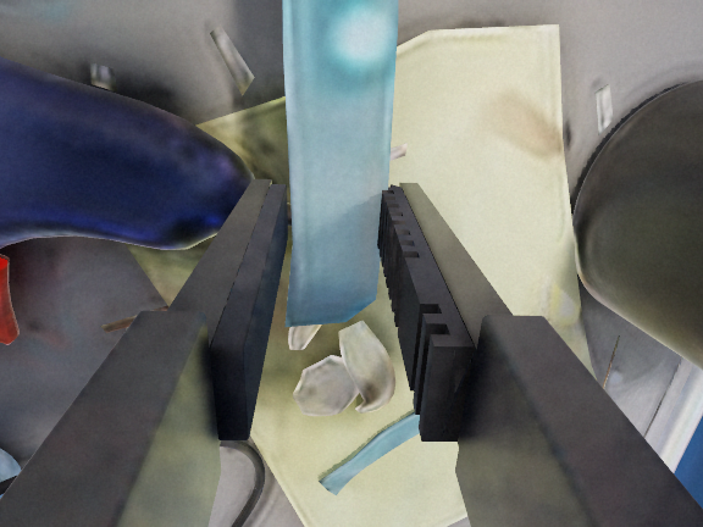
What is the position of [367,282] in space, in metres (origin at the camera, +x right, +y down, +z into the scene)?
(0.003, 0.004, 0.104)

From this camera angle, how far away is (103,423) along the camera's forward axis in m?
0.031

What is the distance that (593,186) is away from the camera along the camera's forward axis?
15.8 centimetres

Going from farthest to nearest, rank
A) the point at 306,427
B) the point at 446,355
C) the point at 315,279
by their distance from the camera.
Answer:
1. the point at 306,427
2. the point at 315,279
3. the point at 446,355

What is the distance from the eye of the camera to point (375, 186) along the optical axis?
91 mm

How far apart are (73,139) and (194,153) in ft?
0.076

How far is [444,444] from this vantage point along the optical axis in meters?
0.189

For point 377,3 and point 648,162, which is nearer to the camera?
point 377,3

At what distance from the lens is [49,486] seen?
2.6 cm

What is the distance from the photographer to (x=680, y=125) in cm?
14.1

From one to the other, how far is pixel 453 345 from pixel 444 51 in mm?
102

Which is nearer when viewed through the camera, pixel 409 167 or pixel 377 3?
pixel 377 3

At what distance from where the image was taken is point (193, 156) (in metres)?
0.107

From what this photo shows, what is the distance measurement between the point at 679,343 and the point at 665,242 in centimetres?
3.1

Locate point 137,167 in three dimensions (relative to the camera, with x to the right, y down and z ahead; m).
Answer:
(-0.045, -0.020, 0.103)

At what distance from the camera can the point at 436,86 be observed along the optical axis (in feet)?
0.427

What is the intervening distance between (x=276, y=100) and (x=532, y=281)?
0.341 feet

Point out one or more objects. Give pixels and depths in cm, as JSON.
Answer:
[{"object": "blue ribbon strip", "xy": [332, 65], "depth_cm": 8.0}]
